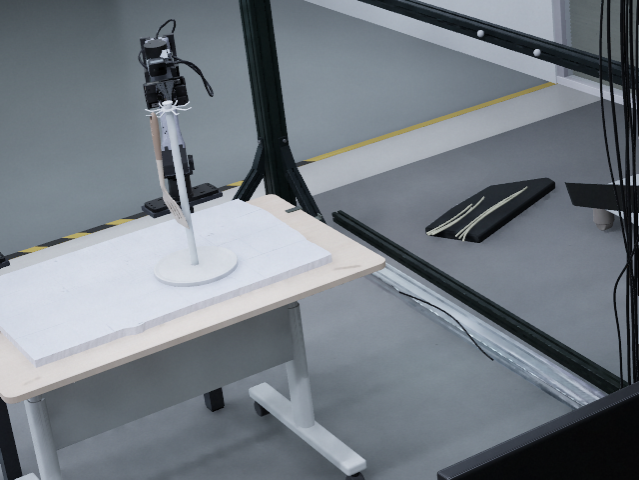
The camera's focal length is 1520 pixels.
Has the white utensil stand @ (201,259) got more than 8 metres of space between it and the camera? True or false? false
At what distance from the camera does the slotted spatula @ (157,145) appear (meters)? approximately 3.59 metres
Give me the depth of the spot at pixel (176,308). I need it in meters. approximately 3.56 metres
